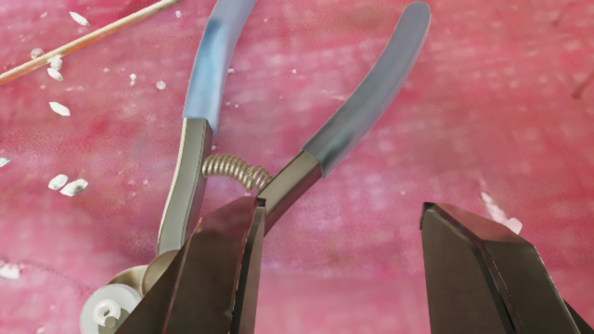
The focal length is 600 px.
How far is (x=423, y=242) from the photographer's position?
107 mm

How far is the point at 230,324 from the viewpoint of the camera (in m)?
0.07

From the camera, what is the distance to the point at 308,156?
214 millimetres

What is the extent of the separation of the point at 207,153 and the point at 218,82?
30 millimetres

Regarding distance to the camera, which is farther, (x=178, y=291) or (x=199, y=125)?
(x=199, y=125)

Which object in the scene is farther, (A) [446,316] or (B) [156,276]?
(B) [156,276]

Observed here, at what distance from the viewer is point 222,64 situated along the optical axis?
0.24m

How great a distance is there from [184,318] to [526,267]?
0.139 feet

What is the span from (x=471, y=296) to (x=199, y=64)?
0.18 m

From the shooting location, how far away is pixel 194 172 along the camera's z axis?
216mm

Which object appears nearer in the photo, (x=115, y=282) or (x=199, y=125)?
(x=115, y=282)

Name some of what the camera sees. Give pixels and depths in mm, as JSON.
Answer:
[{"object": "white chip", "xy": [71, 187], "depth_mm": 232}, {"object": "pliers", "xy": [218, 57], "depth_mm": 240}, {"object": "wooden skewer", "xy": [159, 6], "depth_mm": 271}]

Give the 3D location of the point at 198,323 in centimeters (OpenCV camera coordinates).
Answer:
(-1.1, 1.7, 6.6)

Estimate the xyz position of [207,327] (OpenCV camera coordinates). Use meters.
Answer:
(-0.010, 0.017, 0.066)

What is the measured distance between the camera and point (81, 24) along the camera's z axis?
27.6 cm

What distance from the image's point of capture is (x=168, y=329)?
6.5cm

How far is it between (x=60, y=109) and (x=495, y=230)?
21.0 cm

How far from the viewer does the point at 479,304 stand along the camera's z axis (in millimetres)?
76
